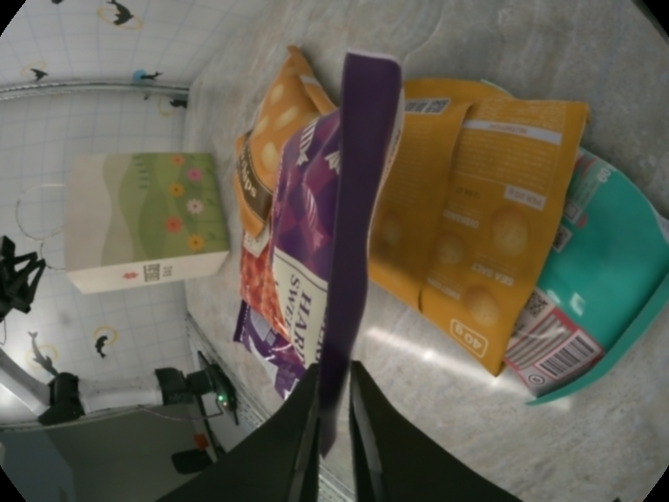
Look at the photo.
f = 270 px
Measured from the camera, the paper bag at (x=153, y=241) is 13.5 inches away.
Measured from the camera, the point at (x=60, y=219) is 19.2 inches away.
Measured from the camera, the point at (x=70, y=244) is 10.1 inches away.
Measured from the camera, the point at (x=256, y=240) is 11.8 inches away.
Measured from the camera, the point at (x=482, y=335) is 4.3 inches away.
